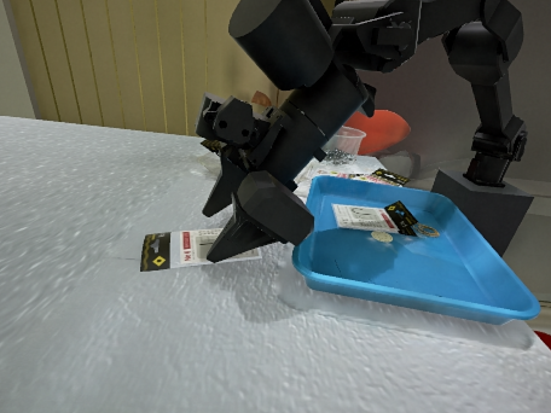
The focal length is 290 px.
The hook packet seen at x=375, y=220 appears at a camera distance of 15.6 inches.
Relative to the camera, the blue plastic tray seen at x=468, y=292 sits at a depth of 10.9 inches.
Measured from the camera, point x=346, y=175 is 21.8 inches away.
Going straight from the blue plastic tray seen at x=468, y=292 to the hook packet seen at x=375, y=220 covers 5.8 inches.
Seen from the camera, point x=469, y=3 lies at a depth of 12.4 inches.
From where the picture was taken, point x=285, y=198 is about 8.4 inches away.
